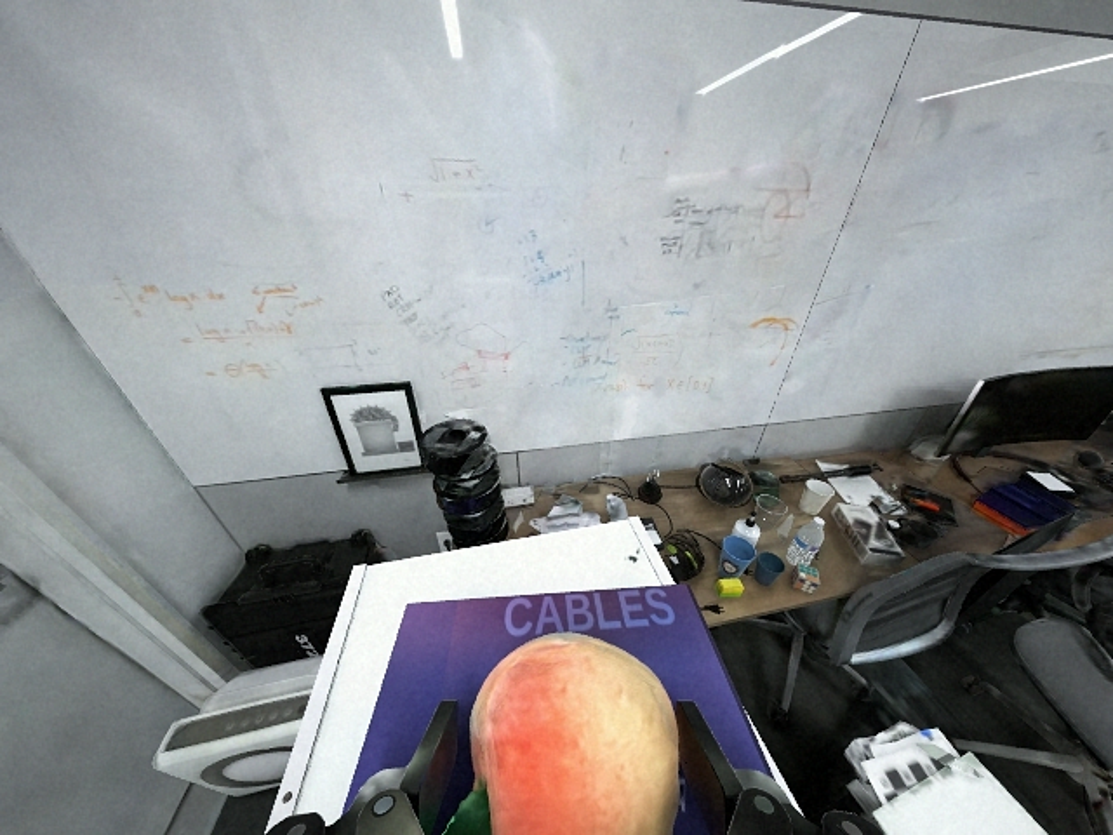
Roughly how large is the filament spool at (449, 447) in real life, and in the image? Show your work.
Actual size: about 20.8 cm
Endpoints: (419, 447), (488, 447)
Size in the image = 488 - 419 = 69 px
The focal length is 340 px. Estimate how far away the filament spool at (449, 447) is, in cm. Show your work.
Distance from the camera = focal length * actual size / size in the image = 340 * 20.8 / 69 = 102.5 cm
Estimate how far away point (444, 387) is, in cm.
112.2
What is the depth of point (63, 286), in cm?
81.5
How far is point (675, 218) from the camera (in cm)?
98.4
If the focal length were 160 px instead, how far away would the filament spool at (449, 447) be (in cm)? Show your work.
Distance from the camera = focal length * actual size / size in the image = 160 * 20.8 / 69 = 48.2 cm
